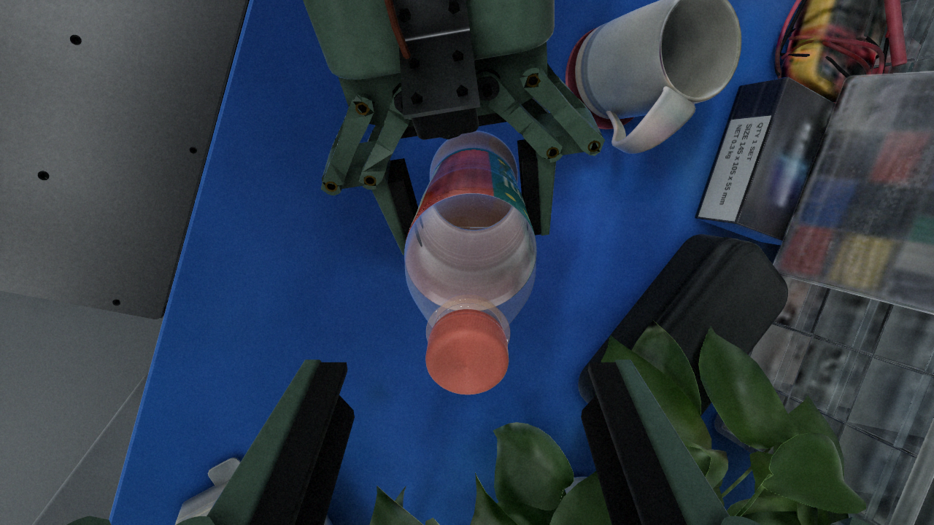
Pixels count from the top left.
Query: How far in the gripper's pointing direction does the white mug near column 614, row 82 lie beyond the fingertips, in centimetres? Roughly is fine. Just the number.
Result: 27
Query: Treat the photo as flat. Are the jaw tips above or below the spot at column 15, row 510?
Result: above
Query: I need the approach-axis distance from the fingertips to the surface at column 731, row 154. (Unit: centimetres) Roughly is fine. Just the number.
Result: 35
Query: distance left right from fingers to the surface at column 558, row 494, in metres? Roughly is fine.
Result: 0.06 right
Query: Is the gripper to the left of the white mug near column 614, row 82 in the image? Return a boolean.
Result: true
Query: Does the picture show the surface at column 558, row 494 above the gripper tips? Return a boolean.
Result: false
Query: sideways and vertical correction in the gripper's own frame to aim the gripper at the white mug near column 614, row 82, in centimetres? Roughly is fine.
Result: 11 right / 6 up
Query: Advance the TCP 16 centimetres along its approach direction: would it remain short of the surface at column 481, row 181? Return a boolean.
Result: false
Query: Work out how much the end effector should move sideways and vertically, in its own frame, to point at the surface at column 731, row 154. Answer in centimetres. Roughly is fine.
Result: 26 right / 2 down
